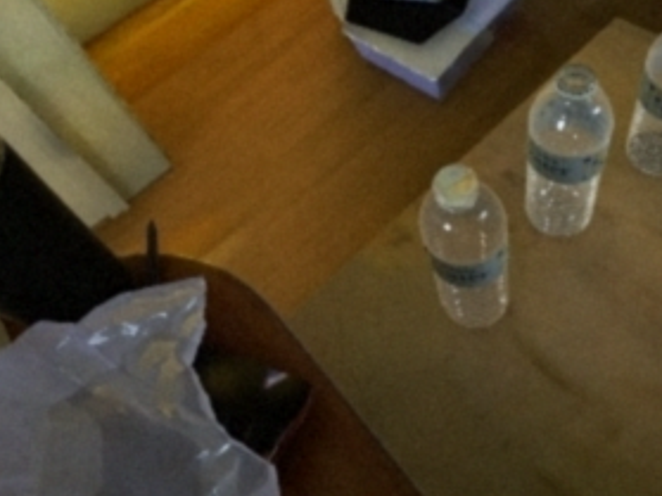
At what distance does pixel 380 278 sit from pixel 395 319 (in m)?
0.042

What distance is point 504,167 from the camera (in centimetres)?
59.2

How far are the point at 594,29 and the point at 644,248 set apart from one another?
150.8 cm

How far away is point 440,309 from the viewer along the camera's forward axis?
0.547 meters

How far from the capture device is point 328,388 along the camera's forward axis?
1.274ft

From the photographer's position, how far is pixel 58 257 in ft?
1.190

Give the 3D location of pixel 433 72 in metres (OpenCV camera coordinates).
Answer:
(0.303, -0.526, 1.613)

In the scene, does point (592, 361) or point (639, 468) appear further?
point (592, 361)

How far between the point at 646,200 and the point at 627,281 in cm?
8.6

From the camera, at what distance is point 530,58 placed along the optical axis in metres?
1.742

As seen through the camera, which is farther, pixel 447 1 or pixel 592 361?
pixel 447 1

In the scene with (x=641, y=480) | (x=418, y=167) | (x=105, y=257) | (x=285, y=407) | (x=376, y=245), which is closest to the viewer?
(x=285, y=407)

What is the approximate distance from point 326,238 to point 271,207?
0.211 meters

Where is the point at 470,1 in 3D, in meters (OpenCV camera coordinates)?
(0.455, -0.801, 1.716)

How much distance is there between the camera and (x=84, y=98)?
1537 mm

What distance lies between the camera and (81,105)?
60.93 inches

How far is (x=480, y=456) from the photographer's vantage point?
491 mm
